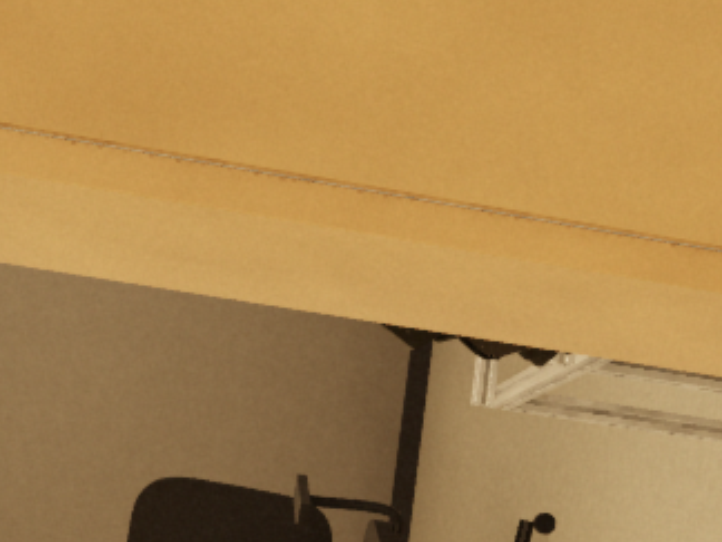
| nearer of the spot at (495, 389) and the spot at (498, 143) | the spot at (498, 143) |
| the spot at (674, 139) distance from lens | 24.8 cm |
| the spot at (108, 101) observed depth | 23.3 cm |
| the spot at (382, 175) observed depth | 23.7 cm |
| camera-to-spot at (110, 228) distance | 25.9 cm |
